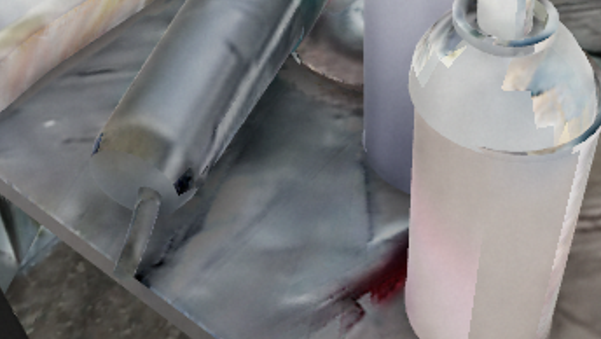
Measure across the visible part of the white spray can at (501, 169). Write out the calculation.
Actual size ~ 5.1 cm
Edge pixels: (412, 168), (588, 171)
Apparent size = sqrt((588 - 412)**2 + (171 - 168)**2) = 176 px
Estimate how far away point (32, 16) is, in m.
0.431
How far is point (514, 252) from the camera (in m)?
0.251
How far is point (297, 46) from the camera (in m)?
0.424
